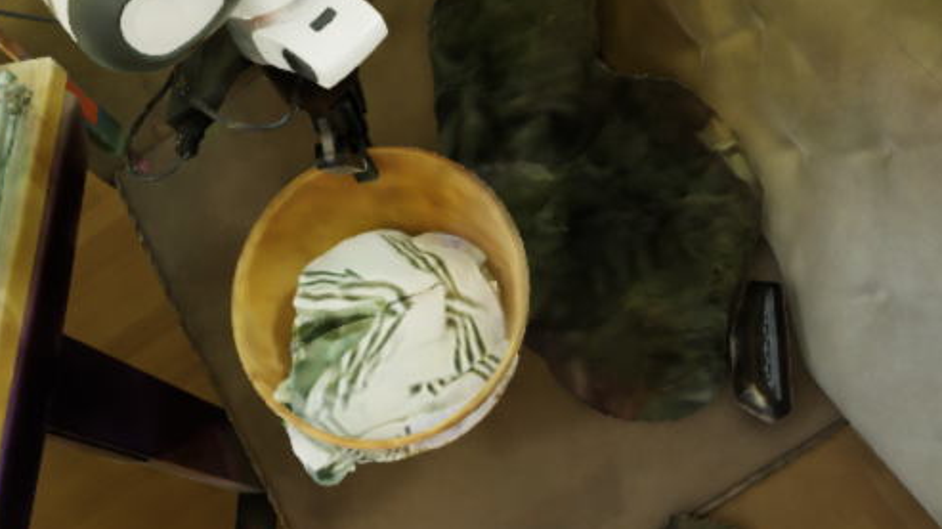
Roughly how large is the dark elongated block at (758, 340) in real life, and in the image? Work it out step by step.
Actual span ≈ 14.4 cm
Edges: (755, 279), (764, 420)
Apparent span = sqrt((764 - 755)^2 + (420 - 279)^2) = 141 px
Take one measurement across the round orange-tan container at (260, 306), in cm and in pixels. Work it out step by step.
Actual span ≈ 28.2 cm
Edges: (237, 349), (523, 250)
Apparent span = sqrt((523 - 237)^2 + (349 - 250)^2) = 303 px
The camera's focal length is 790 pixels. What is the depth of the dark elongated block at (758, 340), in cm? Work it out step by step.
Depth = focal length * actual span / apparent span = 790 * 14.4 / 141 = 80.7 cm
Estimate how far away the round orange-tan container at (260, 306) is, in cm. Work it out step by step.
Depth = focal length * actual span / apparent span = 790 * 28.2 / 303 = 73.5 cm
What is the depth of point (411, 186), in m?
0.782
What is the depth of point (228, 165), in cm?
105.1
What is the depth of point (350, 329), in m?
0.735
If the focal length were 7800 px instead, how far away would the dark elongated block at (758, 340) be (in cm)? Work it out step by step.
Depth = focal length * actual span / apparent span = 7800 * 14.4 / 141 = 796.6 cm
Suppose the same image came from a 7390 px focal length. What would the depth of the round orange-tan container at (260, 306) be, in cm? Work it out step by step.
Depth = focal length * actual span / apparent span = 7390 * 28.2 / 303 = 687.8 cm
